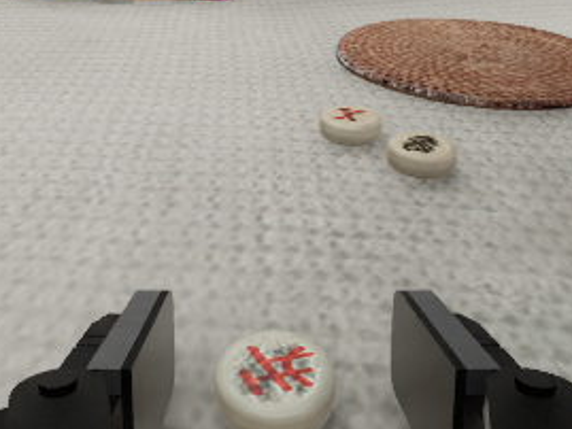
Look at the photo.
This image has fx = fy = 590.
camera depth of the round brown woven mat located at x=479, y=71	31.4 cm
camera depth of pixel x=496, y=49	34.8 cm
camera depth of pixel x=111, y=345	9.2 cm
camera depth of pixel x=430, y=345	9.9 cm
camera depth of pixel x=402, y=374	11.7 cm
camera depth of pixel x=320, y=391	12.3 cm
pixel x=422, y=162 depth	21.7 cm
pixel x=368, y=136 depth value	24.1 cm
